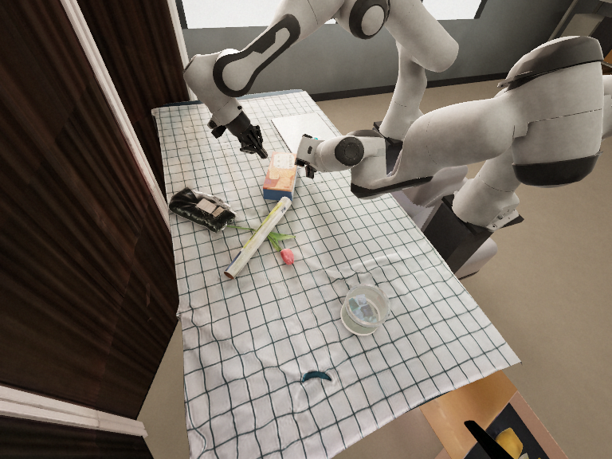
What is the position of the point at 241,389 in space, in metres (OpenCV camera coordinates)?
(-0.131, 0.326, 0.568)

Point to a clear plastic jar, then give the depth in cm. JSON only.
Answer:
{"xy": [354, 328], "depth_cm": 64.1}

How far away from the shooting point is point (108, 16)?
3.339 feet

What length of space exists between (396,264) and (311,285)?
255 mm

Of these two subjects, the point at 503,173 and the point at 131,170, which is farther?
the point at 131,170

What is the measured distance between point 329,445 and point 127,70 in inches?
57.56

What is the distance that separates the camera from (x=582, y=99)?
386 mm

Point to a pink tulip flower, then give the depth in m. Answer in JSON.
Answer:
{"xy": [284, 253], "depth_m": 0.754}

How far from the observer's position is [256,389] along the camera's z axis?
0.570 m

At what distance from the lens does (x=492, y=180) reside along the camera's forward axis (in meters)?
0.796

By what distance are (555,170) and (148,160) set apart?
161.4 cm

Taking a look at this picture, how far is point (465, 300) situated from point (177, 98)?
1439 mm

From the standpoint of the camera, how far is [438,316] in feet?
2.295

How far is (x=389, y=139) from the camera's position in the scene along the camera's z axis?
3.886 ft

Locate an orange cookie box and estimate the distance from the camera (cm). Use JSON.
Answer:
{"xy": [274, 188], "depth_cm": 87.7}

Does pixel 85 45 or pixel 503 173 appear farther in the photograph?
pixel 503 173

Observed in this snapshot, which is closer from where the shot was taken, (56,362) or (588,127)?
(588,127)

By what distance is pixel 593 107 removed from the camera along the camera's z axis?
38.8 centimetres

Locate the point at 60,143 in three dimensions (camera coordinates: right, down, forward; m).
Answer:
(-0.541, -0.189, 0.615)

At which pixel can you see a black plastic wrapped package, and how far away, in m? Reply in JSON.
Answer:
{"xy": [216, 217], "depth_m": 0.818}

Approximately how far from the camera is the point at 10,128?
1.675 feet
